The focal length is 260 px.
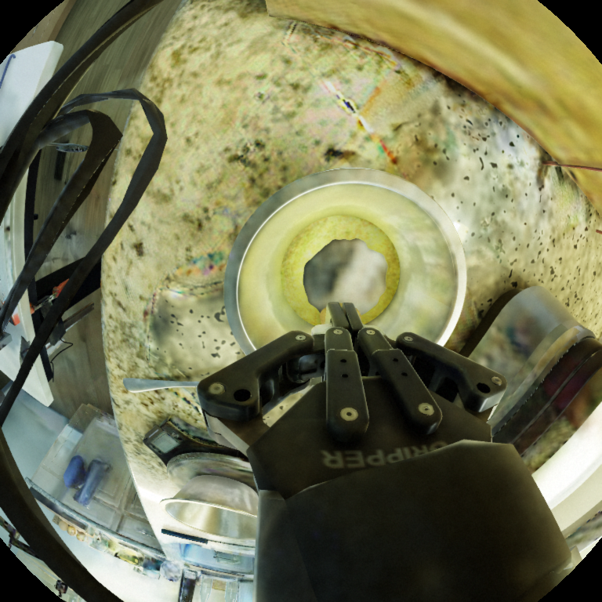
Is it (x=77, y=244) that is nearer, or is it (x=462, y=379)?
(x=462, y=379)

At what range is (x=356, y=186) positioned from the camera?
0.116m

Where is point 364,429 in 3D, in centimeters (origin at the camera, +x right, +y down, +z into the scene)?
(1.8, 3.6, 6.7)

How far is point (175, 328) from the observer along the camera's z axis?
0.202 meters

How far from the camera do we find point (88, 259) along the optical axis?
3.8 centimetres

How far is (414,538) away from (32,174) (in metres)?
0.521

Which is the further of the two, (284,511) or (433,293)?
(433,293)

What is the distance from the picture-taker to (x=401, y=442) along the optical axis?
0.219ft

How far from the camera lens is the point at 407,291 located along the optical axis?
175mm

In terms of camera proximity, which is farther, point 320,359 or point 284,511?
point 320,359

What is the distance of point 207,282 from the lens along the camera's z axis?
0.186m

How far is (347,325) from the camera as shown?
13.4 cm

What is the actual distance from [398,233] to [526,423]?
173mm

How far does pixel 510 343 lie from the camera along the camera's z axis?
155 millimetres

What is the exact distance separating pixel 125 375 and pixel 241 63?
0.972 ft

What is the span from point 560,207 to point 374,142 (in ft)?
0.665

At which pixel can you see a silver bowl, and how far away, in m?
(219, 502), 0.198 m

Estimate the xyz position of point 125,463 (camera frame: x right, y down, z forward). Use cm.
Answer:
(-116.1, 107.3, 123.2)
